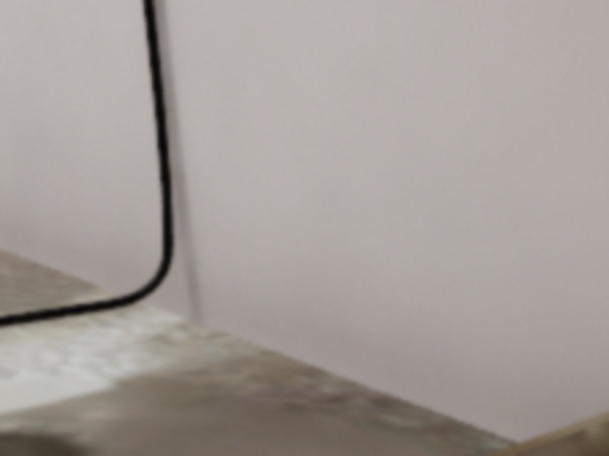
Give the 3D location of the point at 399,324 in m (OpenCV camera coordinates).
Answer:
(0.055, 0.055, 0.632)

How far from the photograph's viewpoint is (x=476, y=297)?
568mm

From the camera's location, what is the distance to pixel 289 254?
2.386ft

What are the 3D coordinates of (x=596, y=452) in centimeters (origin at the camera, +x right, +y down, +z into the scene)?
(10.8, 8.3, 39.8)

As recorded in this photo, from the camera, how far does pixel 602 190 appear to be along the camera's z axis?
1.577 ft

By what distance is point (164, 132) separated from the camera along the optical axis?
0.841 metres

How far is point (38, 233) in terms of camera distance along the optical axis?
1154 mm

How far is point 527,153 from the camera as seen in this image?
51.9cm

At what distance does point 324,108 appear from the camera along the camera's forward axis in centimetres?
66.4

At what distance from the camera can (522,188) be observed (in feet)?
1.724

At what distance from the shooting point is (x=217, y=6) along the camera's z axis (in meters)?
0.757

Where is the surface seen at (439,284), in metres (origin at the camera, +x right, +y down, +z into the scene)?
(0.073, 0.030, 0.594)
